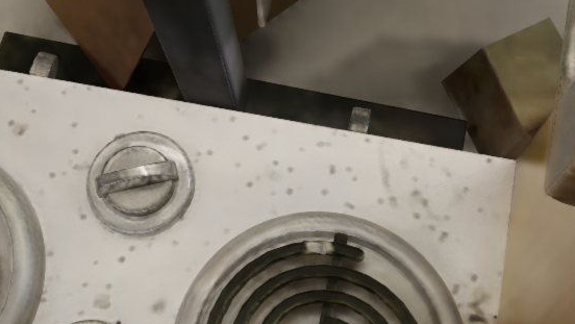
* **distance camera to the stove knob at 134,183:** 14.7 in.
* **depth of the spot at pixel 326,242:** 14.1 in.
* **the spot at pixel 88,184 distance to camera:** 15.1 in.
